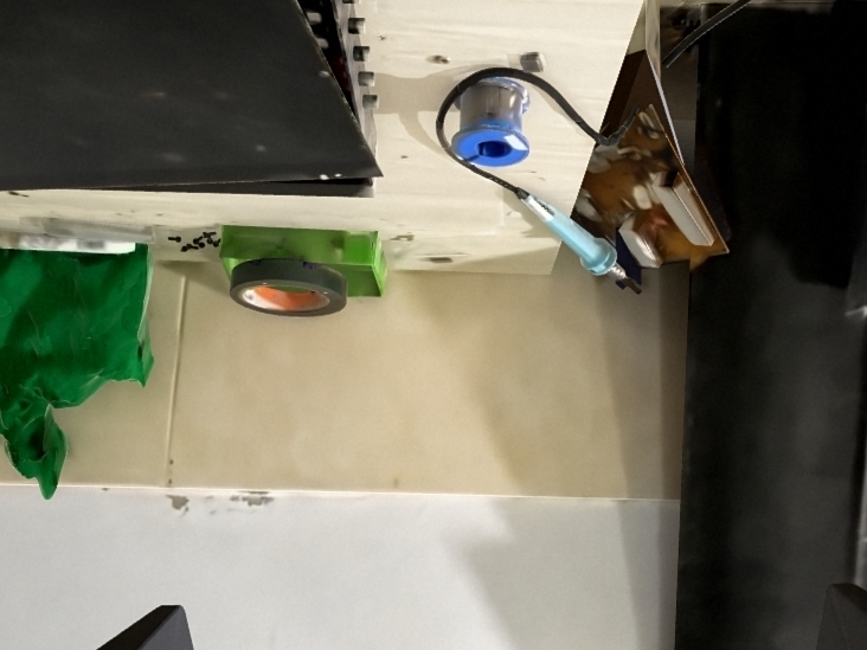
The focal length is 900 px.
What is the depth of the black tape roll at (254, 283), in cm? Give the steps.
Physical span ≈ 10.4 cm
Edges: (229, 287), (347, 287)
Apparent span = 347 - 229 = 118 px
Depth = focal length * physical span / apparent span = 900 * 10.4 / 118 = 79.3 cm
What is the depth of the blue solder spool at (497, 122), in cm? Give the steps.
Physical span ≈ 4.0 cm
Edges: (459, 121), (522, 123)
Apparent span = sqrt((522 - 459)^2 + (123 - 121)^2) = 63 px
Depth = focal length * physical span / apparent span = 900 * 4.0 / 63 = 57.1 cm
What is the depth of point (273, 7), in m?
0.427
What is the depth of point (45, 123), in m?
0.538
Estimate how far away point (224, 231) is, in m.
0.798
